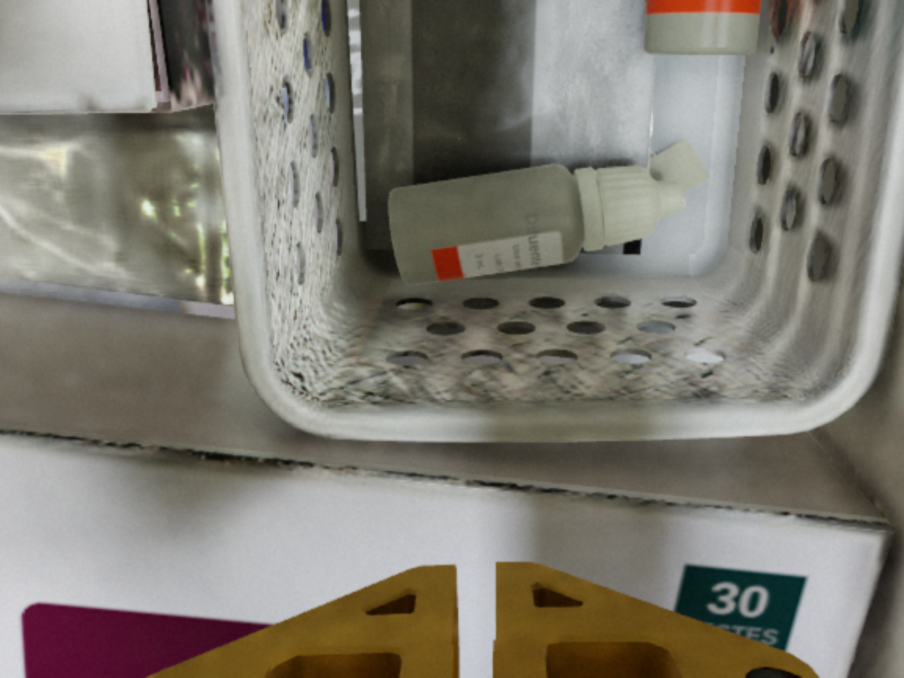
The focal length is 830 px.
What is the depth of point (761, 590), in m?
0.166
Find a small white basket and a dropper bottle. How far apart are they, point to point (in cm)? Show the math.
Small white basket: pixel (291, 339), depth ≈ 17.1 cm
Dropper bottle: pixel (501, 214), depth ≈ 18.7 cm
Gap in the image plane ≈ 5.1 cm
Depth gap = 18.7 − 17.1 = 1.6 cm
Total distance = √(gap in the image plane² + depth gap²) = √(5.1² + 1.6²) = 5.3 cm
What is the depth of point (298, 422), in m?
0.165
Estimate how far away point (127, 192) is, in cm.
21.1
